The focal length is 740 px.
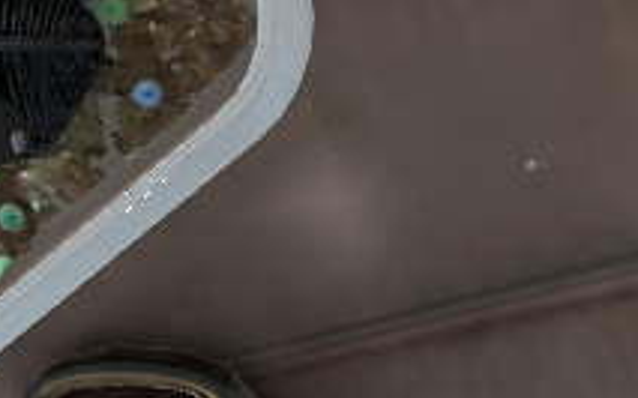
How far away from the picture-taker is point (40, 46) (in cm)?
15.6

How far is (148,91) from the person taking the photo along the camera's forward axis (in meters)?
0.19

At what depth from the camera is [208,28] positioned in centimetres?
18.6

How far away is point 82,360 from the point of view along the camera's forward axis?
0.21 metres

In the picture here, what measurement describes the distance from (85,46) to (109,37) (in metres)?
0.01

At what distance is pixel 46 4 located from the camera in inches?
6.26

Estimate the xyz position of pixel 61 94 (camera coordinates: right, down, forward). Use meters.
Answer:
(-0.060, -0.024, 0.169)

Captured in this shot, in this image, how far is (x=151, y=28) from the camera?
18.8 centimetres

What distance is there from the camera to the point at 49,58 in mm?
161

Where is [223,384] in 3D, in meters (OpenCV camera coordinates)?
(-0.027, 0.050, 0.204)

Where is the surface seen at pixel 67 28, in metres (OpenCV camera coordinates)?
(-0.059, -0.040, 0.168)

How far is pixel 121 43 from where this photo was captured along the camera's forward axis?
7.47 inches

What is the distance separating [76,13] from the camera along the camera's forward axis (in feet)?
0.56
